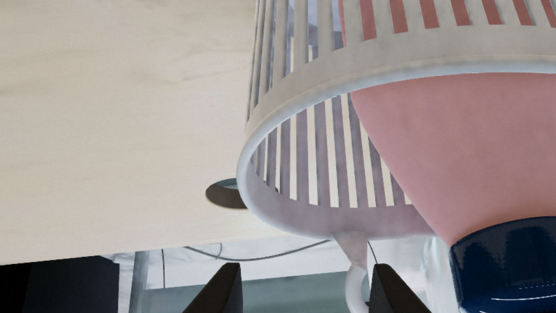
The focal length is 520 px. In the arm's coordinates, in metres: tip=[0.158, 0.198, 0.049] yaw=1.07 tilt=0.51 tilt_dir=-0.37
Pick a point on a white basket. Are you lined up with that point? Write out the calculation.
White basket: at (320, 81)
Going straight down, the gripper lands: above the picture
Offset right in the picture ≈ 0.006 m
Offset up in the picture ≈ 0.014 m (measured parallel to the ground, though from here the point appears below the landing spot)
Picture right, in the arm's axes = (cos(yaw), sin(yaw)) = (cos(1.07), sin(1.07)) = (0.480, 0.877)
Picture up, in the arm's axes = (-sin(yaw), cos(yaw)) = (-0.877, 0.480)
Move = offset right × picture right + offset up × picture up = 0.006 × (0.480, 0.877) + 0.014 × (-0.877, 0.480) = (-0.009, 0.012) m
Target = tip + move = (0.158, 0.198) + (-0.009, 0.012) = (0.149, 0.210) m
Distance to move = √((-0.009)² + 0.012²) = 0.015 m
Lined up (within 0.02 m)? 0.015 < 0.02, so yes
